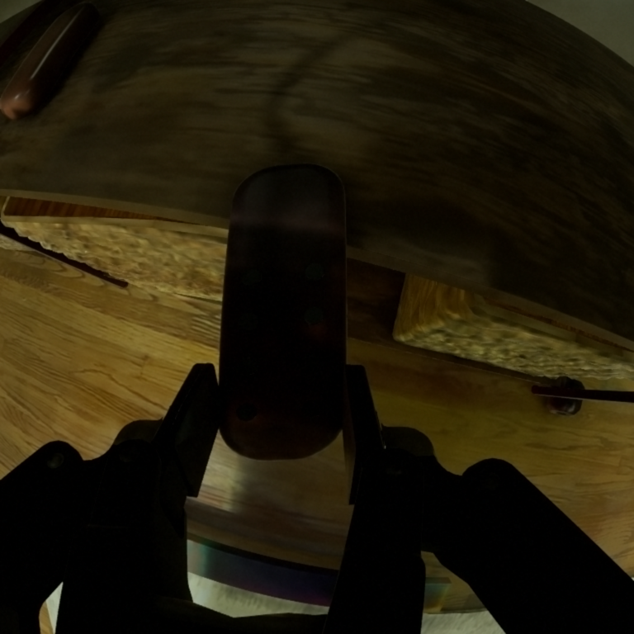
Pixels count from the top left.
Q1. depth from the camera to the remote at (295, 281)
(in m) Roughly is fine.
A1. 0.11

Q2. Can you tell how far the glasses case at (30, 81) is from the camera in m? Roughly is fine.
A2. 0.13

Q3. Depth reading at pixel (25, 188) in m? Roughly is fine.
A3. 0.14

